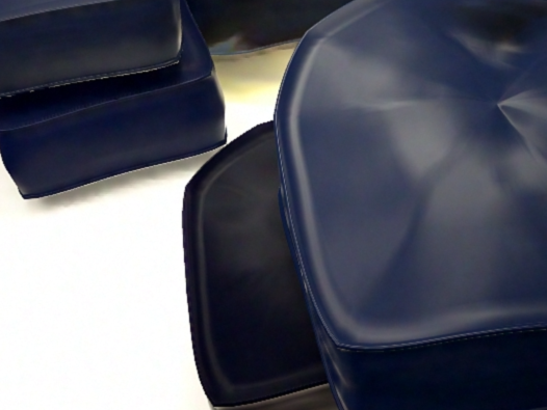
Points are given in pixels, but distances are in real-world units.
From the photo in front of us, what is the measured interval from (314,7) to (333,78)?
671mm

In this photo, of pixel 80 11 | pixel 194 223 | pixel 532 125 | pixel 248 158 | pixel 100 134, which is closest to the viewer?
pixel 532 125

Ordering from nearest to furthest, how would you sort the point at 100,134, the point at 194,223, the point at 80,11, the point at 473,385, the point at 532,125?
the point at 473,385 < the point at 532,125 < the point at 194,223 < the point at 80,11 < the point at 100,134

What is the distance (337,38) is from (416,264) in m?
0.32

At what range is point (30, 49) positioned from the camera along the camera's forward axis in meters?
1.32

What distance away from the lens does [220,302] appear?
1.01 m

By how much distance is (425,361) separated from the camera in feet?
2.61

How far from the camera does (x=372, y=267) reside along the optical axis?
840mm

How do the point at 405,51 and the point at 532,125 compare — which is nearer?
the point at 532,125

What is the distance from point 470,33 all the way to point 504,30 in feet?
0.11

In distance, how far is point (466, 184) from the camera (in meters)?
0.87

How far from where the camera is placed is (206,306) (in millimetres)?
1014

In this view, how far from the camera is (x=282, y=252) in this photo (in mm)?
1049

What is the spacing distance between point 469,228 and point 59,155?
71.1 cm

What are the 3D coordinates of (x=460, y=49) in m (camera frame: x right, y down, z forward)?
(0.178, -0.149, 1.006)

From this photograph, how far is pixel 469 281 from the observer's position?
814 mm

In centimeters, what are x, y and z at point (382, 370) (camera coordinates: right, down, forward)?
(8.3, 12.6, 80.1)

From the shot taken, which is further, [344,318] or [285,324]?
[285,324]

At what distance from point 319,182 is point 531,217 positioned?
187 mm

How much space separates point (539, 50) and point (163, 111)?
22.24 inches

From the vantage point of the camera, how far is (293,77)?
1.04 m

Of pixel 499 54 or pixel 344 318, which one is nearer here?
pixel 344 318

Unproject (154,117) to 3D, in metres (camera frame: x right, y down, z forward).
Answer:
(-0.160, -0.117, 1.398)
